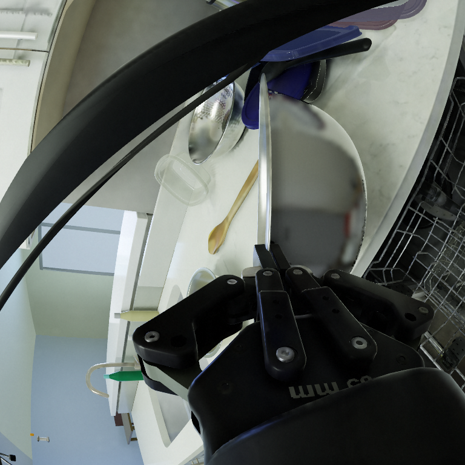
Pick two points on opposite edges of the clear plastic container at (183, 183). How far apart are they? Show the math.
Real span ≈ 17.3 cm
Edge pixels: (162, 156), (205, 199)
Span in pixels = √((205 − 162)² + (199 − 156)²) = 61 px
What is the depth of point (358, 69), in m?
0.324
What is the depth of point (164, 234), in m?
0.944
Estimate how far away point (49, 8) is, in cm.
25.4
